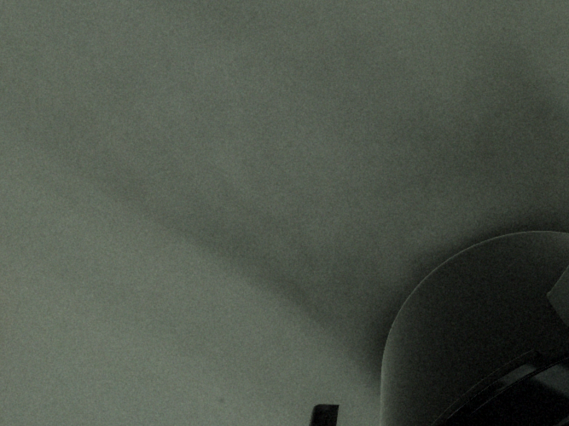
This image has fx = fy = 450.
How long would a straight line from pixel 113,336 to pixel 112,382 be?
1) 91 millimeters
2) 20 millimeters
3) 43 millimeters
2

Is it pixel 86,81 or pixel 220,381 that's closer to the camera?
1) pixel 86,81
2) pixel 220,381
1

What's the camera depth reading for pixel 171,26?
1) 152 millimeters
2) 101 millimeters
1

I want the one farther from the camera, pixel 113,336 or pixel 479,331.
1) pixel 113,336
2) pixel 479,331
1

